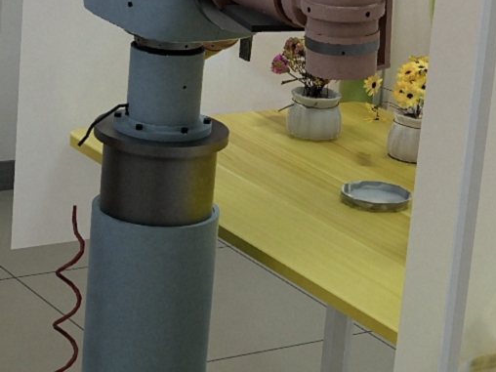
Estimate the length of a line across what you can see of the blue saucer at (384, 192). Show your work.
Physical span: about 10.8 cm
Opposite edges: (340, 191), (410, 199)
Apparent span = sqrt((410 - 340)^2 + (199 - 191)^2) = 70 px
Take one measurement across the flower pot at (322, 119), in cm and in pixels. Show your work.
Physical span: about 18.2 cm
Opposite edges: (293, 38), (321, 139)
Apparent span = sqrt((321 - 293)^2 + (139 - 38)^2) = 105 px
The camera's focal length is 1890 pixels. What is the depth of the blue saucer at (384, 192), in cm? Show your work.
Distance from the camera = focal length * physical span / apparent span = 1890 * 10.8 / 70 = 291.6 cm
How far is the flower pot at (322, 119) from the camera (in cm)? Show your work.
Distance from the camera = focal length * physical span / apparent span = 1890 * 18.2 / 105 = 327.6 cm
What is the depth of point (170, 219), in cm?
254.1
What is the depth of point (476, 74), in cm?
208.9
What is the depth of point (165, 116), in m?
2.525
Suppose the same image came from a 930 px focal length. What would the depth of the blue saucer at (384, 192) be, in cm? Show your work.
Distance from the camera = focal length * physical span / apparent span = 930 * 10.8 / 70 = 143.5 cm
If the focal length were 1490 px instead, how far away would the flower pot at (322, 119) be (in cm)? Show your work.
Distance from the camera = focal length * physical span / apparent span = 1490 * 18.2 / 105 = 258.3 cm
